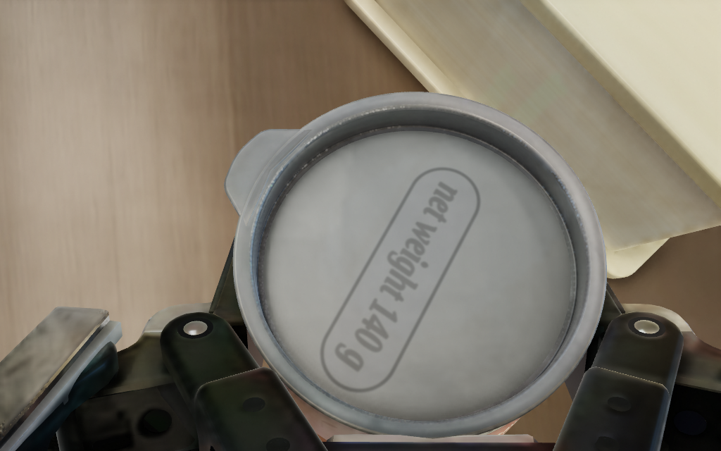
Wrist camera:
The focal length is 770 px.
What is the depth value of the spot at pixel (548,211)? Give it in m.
0.147m.

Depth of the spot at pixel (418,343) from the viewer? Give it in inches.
5.4in.

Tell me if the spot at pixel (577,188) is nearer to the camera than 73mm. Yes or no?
No.

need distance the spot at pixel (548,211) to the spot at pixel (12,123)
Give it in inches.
8.3in.

